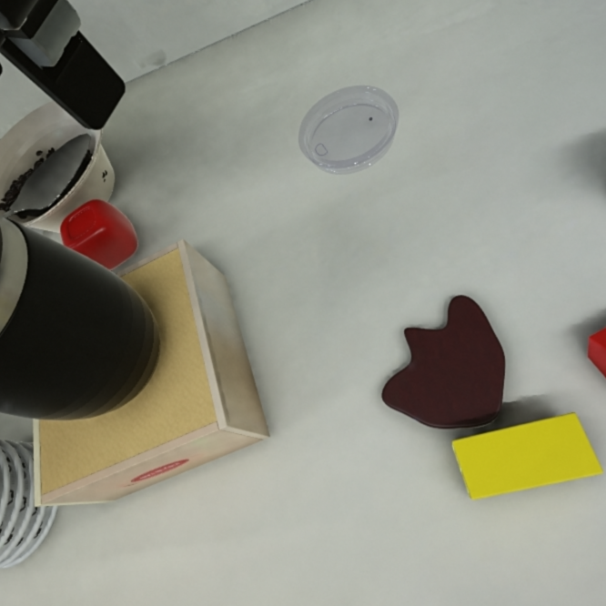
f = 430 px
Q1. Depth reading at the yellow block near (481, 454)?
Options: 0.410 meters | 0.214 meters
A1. 0.214 meters

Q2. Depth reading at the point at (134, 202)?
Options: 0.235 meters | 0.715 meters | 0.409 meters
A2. 0.409 meters

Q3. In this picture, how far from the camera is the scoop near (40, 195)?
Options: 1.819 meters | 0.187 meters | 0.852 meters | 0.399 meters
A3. 0.399 meters

